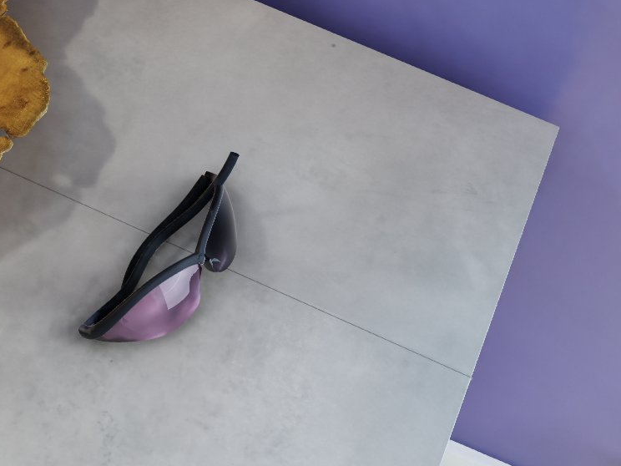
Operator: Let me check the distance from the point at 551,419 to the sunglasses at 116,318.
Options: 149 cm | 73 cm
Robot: 73 cm
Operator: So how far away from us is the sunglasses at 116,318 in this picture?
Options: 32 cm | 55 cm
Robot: 55 cm
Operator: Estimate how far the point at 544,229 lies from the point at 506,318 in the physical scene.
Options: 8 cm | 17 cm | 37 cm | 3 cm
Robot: 17 cm
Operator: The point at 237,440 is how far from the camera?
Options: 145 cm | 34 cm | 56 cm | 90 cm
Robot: 56 cm
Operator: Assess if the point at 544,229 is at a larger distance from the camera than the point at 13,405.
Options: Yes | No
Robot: Yes
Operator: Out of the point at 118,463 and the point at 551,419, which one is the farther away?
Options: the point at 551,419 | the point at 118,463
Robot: the point at 551,419
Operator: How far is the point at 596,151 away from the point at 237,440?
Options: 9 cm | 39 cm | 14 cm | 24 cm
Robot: 39 cm
